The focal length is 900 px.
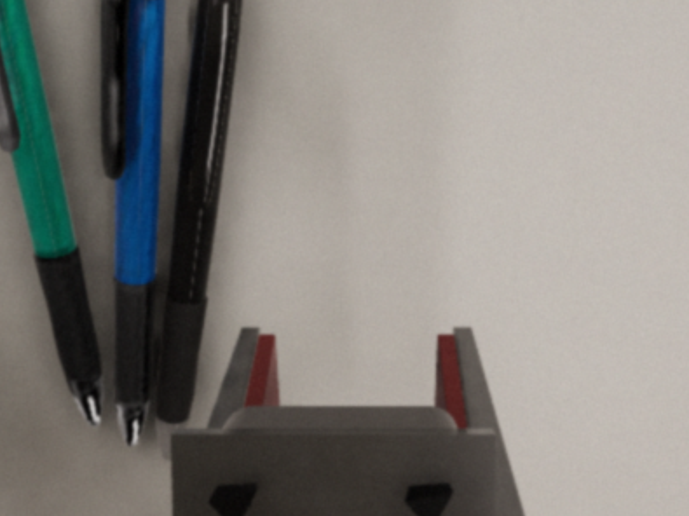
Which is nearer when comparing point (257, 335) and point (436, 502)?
point (436, 502)

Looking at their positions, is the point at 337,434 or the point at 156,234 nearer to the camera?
the point at 337,434

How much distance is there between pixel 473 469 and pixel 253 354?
92mm

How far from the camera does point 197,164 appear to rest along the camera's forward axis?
8.03 inches

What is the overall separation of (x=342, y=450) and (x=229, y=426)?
0.048 feet

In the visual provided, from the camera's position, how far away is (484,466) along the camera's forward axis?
7.4cm

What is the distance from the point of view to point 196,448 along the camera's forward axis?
0.075 meters

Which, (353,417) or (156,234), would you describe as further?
(156,234)

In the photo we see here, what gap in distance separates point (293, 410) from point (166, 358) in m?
0.151

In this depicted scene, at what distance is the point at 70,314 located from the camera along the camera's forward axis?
230 millimetres

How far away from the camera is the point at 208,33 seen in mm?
190

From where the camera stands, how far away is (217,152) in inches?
8.01

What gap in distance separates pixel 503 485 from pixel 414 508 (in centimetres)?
6.1

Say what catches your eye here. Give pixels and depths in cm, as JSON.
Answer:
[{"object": "black click pen", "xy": [208, 115], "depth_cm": 19.9}, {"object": "blue click pen", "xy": [140, 51], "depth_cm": 19.7}]

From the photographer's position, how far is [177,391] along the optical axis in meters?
0.239

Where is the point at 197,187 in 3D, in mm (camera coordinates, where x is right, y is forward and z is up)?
(-33, 207, 16)

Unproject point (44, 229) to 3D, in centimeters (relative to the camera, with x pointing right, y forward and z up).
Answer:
(-7.2, 21.8, 0.7)

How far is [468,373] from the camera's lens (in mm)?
155
